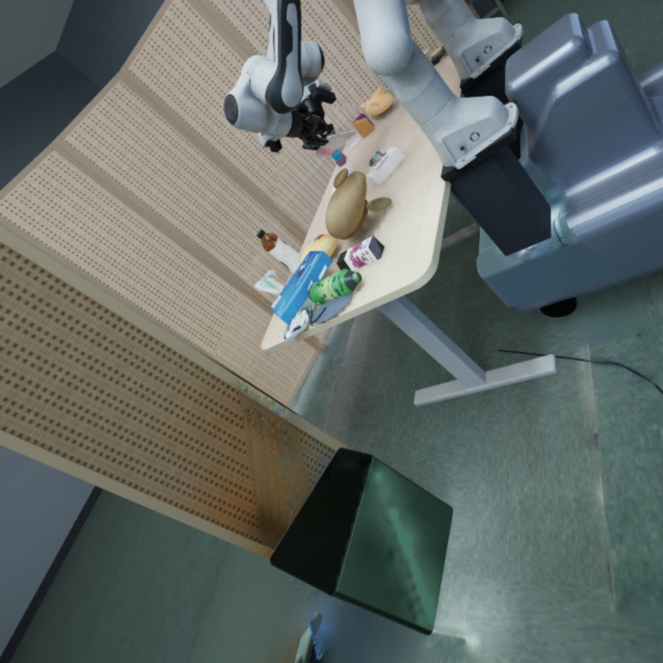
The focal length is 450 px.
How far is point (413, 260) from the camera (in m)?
1.108
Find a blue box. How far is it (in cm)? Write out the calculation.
Position in the image: (319, 266)
Endpoints: (278, 317), (324, 252)
Size in the image = √((324 − 278)² + (317 − 252)²) = 80 px
Real size ≈ 23.6 cm
Depth = focal length × real size ÷ size in the image = 450 × 23.6 ÷ 80 = 132.8 cm
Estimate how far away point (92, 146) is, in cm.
211.2
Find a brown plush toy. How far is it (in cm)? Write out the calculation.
Position in the image: (349, 196)
Endpoints: (326, 226), (366, 186)
Size in the image = √((366 − 326)² + (226 − 186)²) = 57 px
Real size ≈ 16.2 cm
Depth = focal length × real size ÷ size in the image = 450 × 16.2 ÷ 57 = 127.9 cm
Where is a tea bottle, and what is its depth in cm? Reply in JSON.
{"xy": [285, 251], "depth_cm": 158.9}
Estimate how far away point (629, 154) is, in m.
1.248
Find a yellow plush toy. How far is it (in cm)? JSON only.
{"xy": [377, 99], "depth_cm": 195.8}
